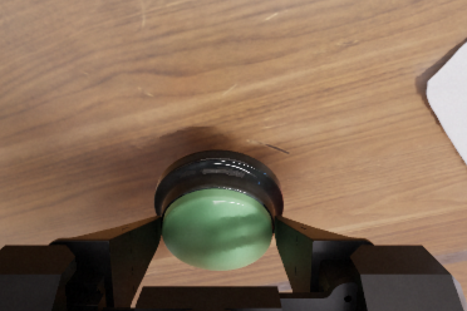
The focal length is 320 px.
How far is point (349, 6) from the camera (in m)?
0.203
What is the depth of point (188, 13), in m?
0.206
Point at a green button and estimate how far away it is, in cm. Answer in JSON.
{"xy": [210, 187], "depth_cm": 18.4}
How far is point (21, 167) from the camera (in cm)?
27.6
